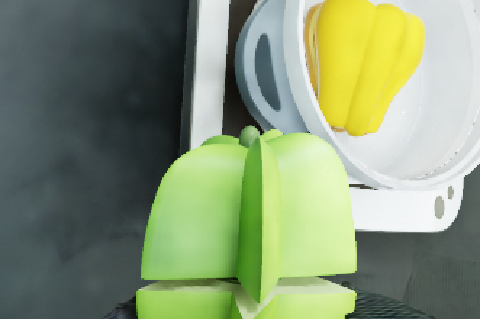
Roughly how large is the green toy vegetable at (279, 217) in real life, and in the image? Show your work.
Physical size ≈ 4.3 cm
Opposite edges: (153, 200), (353, 227)
Size in the image = √((353 − 153)² + (227 − 200)²) = 202 px
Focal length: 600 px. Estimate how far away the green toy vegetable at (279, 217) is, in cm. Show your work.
Depth = focal length × physical size ÷ size in the image = 600 × 4.3 ÷ 202 = 12.8 cm
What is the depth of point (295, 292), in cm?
12.6
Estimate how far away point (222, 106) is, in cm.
26.0
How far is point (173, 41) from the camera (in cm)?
28.7
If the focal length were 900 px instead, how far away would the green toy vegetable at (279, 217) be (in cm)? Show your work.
Depth = focal length × physical size ÷ size in the image = 900 × 4.3 ÷ 202 = 19.2 cm
